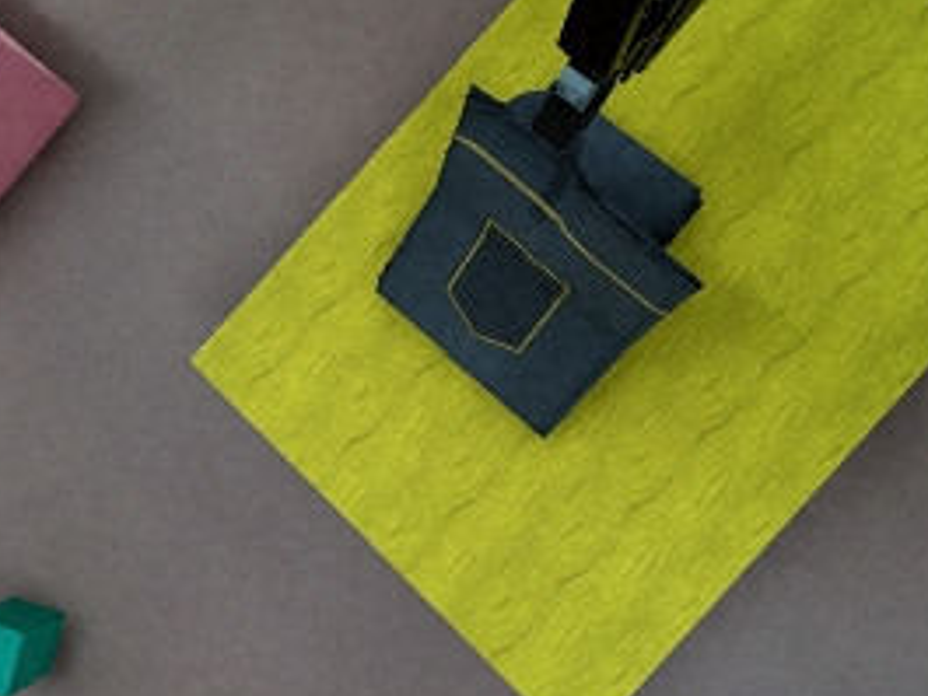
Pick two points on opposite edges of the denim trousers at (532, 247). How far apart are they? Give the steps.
Actual size ≈ 18.4 cm
Opposite edges: (445, 350), (628, 136)
Size in the image = √((628 - 445)² + (350 - 136)²) = 282 px
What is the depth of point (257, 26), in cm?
62.7
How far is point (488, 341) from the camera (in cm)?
45.4
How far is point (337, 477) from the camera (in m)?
0.48
